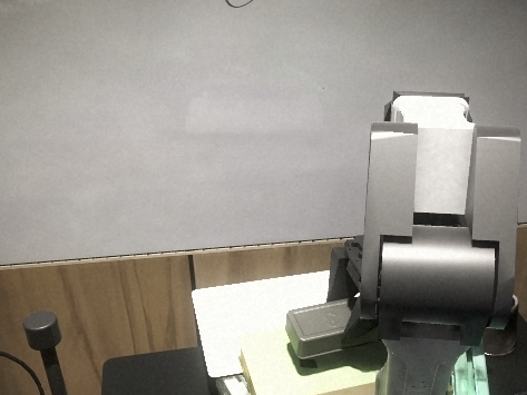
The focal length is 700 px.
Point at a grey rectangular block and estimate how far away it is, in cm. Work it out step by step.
Position in the image: (303, 324)
Edge pixels: (326, 302), (337, 351)
Size in the image = sqrt((337 - 326)^2 + (351 - 302)^2) = 50 px
True size ≈ 5.7 cm
Distance from the camera = focal length * true size / size in the image = 700 * 5.7 / 50 = 79.8 cm
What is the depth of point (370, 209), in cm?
42.1
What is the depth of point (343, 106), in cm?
118.5
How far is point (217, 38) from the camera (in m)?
1.094
